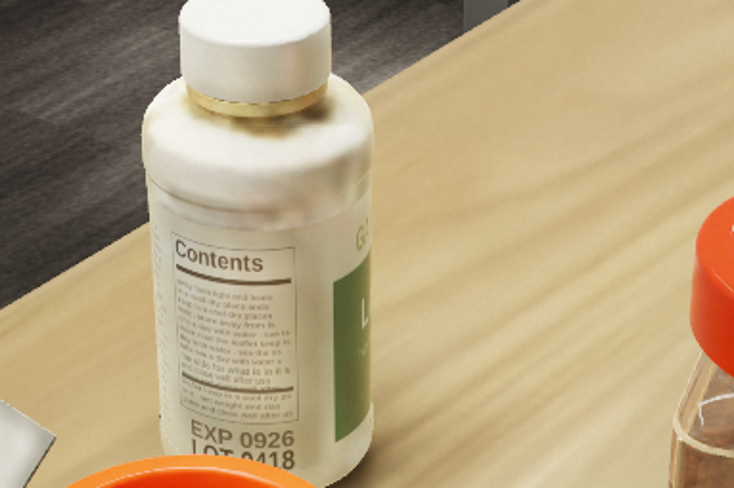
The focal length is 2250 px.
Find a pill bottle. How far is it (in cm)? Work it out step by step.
Pixel: (278, 245)
Edges: (153, 281), (371, 281)
Size in pixels = 371 - 153 = 218 px
Real size: about 4.1 cm
Depth = focal length * real size / size in pixels = 2250 * 4.1 / 218 = 42.3 cm
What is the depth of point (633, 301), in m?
0.503
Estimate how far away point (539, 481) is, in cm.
44.3
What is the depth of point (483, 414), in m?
0.463
